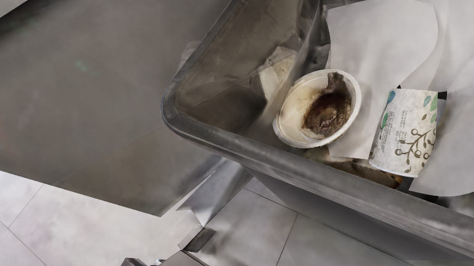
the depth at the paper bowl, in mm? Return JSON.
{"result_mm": 459}
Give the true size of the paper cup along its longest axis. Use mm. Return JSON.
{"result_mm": 115}
